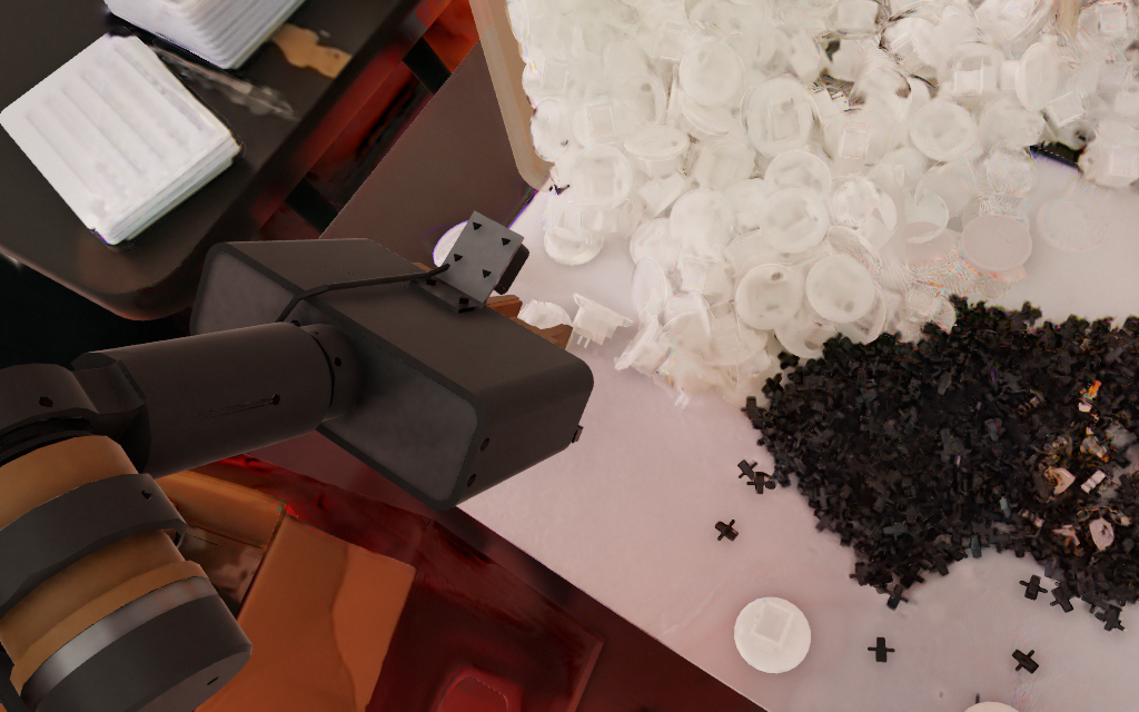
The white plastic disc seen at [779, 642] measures three centimetres across.
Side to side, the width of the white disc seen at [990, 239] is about three centimetres.
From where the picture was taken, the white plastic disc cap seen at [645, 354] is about fifty-one centimetres away.
